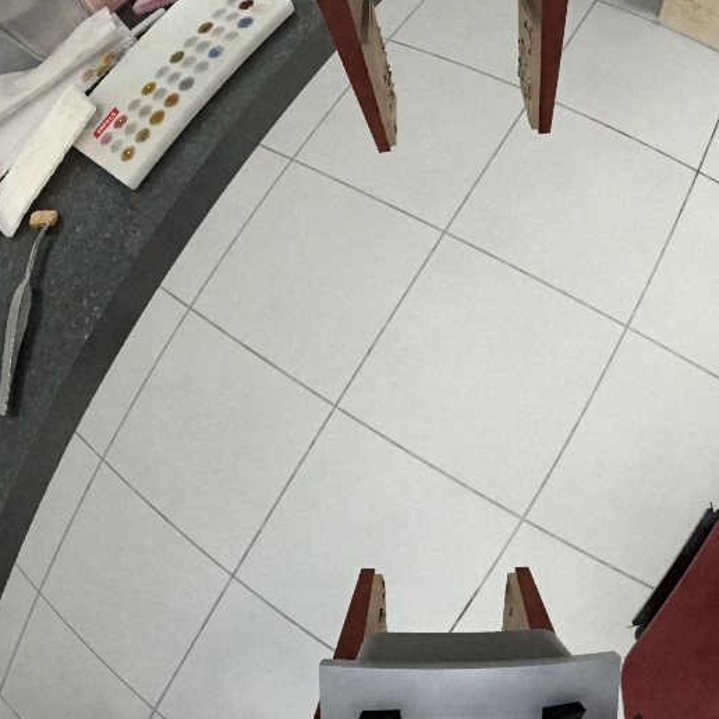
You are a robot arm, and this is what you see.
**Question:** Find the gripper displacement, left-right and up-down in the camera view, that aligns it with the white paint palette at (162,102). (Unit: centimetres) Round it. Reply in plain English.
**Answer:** Roughly 16 cm left and 18 cm up.

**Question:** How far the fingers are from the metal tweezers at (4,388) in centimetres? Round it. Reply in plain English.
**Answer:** About 28 cm straight-line.

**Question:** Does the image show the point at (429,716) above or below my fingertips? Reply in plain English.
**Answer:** The point at (429,716) appears below the fingertips in the image.

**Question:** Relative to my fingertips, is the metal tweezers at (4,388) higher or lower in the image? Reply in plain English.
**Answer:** In the image, the metal tweezers at (4,388) appears higher than the fingertips.

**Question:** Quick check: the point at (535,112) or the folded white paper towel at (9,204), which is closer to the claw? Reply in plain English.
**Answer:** Closer one's the point at (535,112).

